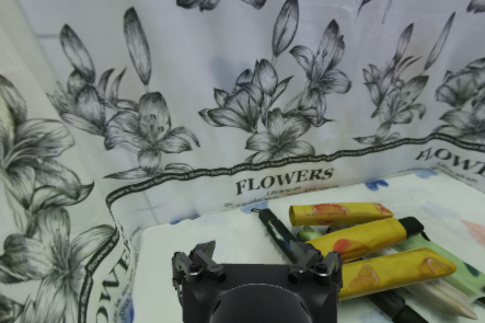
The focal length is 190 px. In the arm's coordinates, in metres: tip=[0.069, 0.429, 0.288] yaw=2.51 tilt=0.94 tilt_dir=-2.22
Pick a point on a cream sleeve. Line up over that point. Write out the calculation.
Cream sleeve: pixel (455, 302)
Going straight down, the gripper lands at: (250, 308)
Error right in the image ≈ 0.329 m
Error up in the image ≈ -0.005 m, ignoring height (the point only appears above the landing spot because of the viewpoint)
Image right, in the arm's axes = (cos(yaw), sin(yaw)) = (cos(2.51), sin(2.51)) = (-0.807, 0.590)
Image up, in the arm's axes = (-sin(yaw), cos(yaw)) = (-0.590, -0.807)
Move = error right × image right + error up × image up = 0.329 × (-0.807, 0.590) + (-0.005) × (-0.590, -0.807) = (-0.263, 0.198) m
Target = tip + move = (0.069, 0.429) + (-0.263, 0.198) = (-0.194, 0.627) m
Distance to move = √((-0.263)² + 0.198²) = 0.329 m
Lined up before moving (within 0.02 m)? 0.329 ≥ 0.02, so no
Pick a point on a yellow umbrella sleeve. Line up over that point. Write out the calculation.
Yellow umbrella sleeve: pixel (311, 217)
Going straight down, the gripper lands at: (250, 308)
Error right in the image ≈ 0.137 m
Error up in the image ≈ 0.148 m
Image right, in the arm's axes = (cos(yaw), sin(yaw)) = (cos(2.51), sin(2.51)) = (-0.807, 0.590)
Image up, in the arm's axes = (-sin(yaw), cos(yaw)) = (-0.590, -0.807)
Move = error right × image right + error up × image up = 0.137 × (-0.807, 0.590) + 0.148 × (-0.590, -0.807) = (-0.198, -0.039) m
Target = tip + move = (0.069, 0.429) + (-0.198, -0.039) = (-0.129, 0.390) m
Distance to move = √((-0.198)² + (-0.039)²) = 0.202 m
Lined up before moving (within 0.02 m)? 0.202 ≥ 0.02, so no
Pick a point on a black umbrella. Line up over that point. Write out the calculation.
Black umbrella: pixel (414, 230)
Going straight down, the gripper lands at: (250, 308)
Error right in the image ≈ 0.331 m
Error up in the image ≈ 0.115 m
Image right, in the arm's axes = (cos(yaw), sin(yaw)) = (cos(2.51), sin(2.51)) = (-0.807, 0.590)
Image up, in the arm's axes = (-sin(yaw), cos(yaw)) = (-0.590, -0.807)
Move = error right × image right + error up × image up = 0.331 × (-0.807, 0.590) + 0.115 × (-0.590, -0.807) = (-0.335, 0.102) m
Target = tip + move = (0.069, 0.429) + (-0.335, 0.102) = (-0.266, 0.531) m
Distance to move = √((-0.335)² + 0.102²) = 0.350 m
Lined up before moving (within 0.02 m)? 0.350 ≥ 0.02, so no
